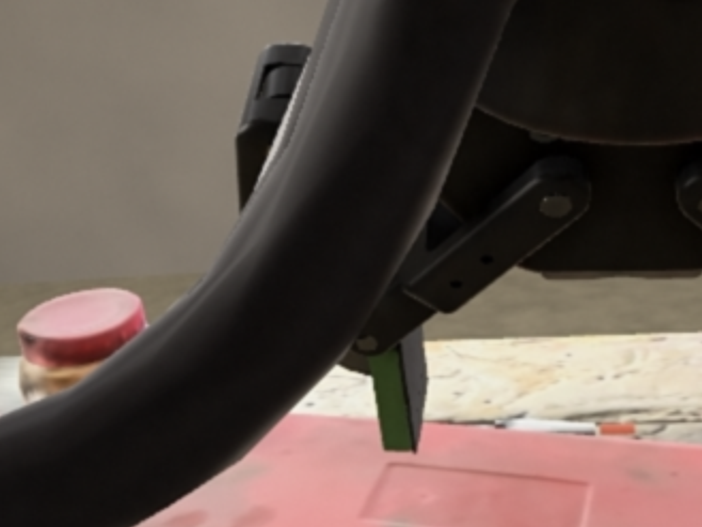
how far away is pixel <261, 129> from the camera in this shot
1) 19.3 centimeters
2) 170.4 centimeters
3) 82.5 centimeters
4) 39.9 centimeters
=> 1)
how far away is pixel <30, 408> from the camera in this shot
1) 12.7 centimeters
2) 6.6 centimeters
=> 1)
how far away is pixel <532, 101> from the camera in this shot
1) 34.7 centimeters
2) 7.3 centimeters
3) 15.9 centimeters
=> 3)
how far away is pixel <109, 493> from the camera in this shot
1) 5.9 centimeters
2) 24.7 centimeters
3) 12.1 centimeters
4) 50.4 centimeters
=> 3)
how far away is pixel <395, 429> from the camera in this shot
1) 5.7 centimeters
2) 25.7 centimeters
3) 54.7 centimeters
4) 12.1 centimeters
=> 2)
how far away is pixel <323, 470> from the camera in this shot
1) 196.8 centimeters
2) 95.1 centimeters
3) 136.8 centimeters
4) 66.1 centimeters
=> 4)
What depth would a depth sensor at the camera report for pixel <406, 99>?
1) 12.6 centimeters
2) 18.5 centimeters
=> 1)
